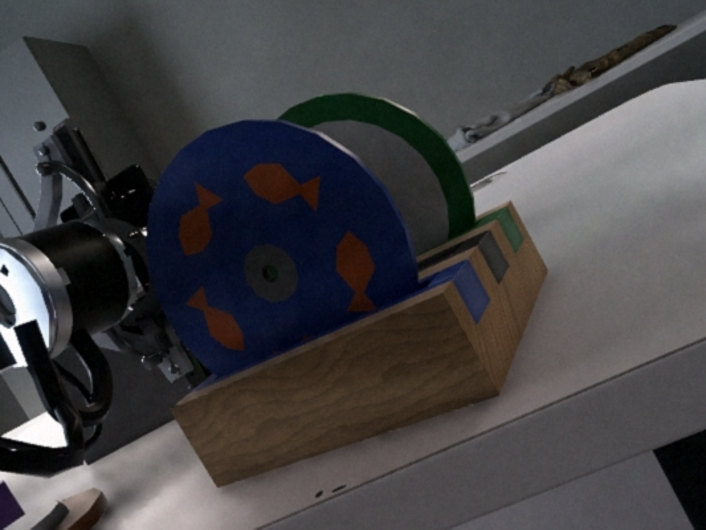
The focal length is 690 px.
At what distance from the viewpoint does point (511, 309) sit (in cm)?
27.5

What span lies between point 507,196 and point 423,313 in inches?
17.92

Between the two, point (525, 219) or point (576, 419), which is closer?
point (576, 419)

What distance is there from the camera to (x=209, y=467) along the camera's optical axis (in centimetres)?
29.3

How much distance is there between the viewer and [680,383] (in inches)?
7.75

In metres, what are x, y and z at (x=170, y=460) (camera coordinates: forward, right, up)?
(0.388, -0.103, -0.110)

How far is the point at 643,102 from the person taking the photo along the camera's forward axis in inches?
31.43

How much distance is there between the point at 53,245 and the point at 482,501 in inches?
8.47

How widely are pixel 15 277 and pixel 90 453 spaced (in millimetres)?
246

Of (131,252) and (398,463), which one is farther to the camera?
(131,252)

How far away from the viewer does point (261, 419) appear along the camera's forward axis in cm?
27.3

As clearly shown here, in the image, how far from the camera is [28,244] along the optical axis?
301 mm

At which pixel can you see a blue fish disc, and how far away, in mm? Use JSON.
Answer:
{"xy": [199, 227], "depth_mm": 280}

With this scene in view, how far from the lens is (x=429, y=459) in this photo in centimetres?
21.6

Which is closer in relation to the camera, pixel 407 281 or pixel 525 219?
pixel 407 281

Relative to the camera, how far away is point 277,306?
0.914 ft

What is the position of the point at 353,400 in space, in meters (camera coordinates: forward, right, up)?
(0.254, 0.000, -0.050)

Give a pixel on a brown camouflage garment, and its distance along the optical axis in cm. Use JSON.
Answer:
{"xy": [604, 61], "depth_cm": 193.8}

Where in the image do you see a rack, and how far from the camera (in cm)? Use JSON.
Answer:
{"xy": [424, 374], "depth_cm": 23.9}

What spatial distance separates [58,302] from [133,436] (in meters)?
0.228
